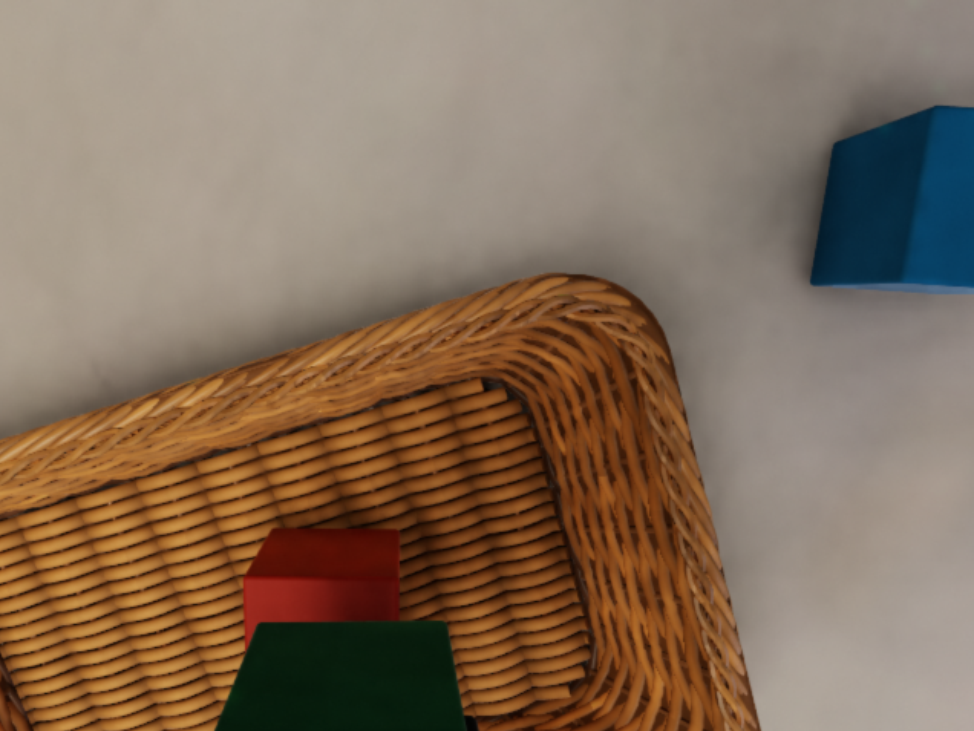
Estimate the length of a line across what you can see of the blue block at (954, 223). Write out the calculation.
Physical span: about 5.6 cm
Edge pixels: (950, 294), (962, 107)
Span in pixels = sqrt((962 - 950)^2 + (294 - 107)^2) = 187 px
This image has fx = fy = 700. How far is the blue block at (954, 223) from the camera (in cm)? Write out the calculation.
Distance from the camera = focal length * physical span / span in pixels = 700 * 5.6 / 187 = 21.0 cm
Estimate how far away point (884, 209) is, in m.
0.218
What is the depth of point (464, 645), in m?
0.276
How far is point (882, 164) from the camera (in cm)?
22.0
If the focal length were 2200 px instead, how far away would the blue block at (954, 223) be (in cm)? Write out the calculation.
Distance from the camera = focal length * physical span / span in pixels = 2200 * 5.6 / 187 = 65.9 cm
